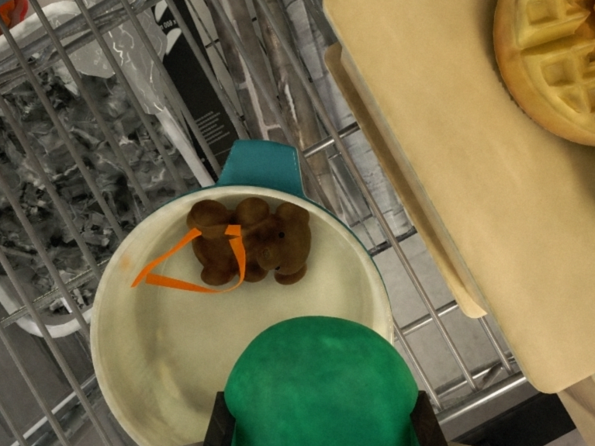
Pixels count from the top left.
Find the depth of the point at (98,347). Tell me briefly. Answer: Roughly 255 mm.
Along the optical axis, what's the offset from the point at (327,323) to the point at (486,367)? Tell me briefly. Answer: 150 mm.
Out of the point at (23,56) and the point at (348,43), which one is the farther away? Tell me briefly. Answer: Probably the point at (23,56).
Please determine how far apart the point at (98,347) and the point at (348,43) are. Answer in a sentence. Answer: I'd say 159 mm.
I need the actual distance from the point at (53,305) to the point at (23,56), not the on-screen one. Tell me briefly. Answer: Straight line: 590 mm.
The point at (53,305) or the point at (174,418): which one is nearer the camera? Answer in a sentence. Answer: The point at (174,418) is nearer.
